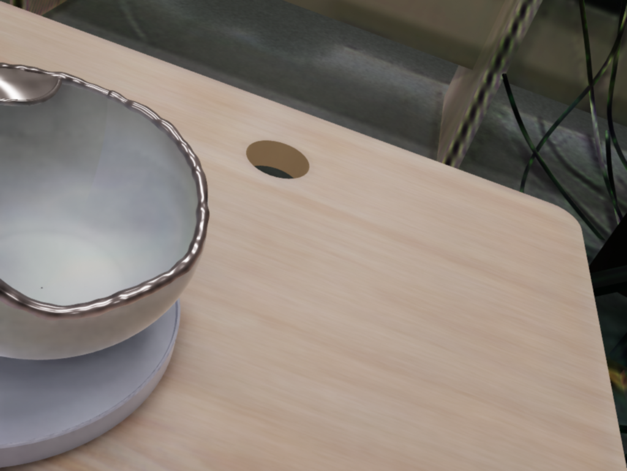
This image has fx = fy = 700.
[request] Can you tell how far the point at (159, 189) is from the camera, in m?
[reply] Around 0.360 m
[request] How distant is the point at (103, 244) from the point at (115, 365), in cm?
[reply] Around 7.0 cm
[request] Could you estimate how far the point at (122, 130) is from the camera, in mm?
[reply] Around 353 mm
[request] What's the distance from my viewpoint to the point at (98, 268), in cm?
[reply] Around 35.6 cm
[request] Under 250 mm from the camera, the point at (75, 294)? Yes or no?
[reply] No
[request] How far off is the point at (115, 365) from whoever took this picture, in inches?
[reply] Around 12.8 in
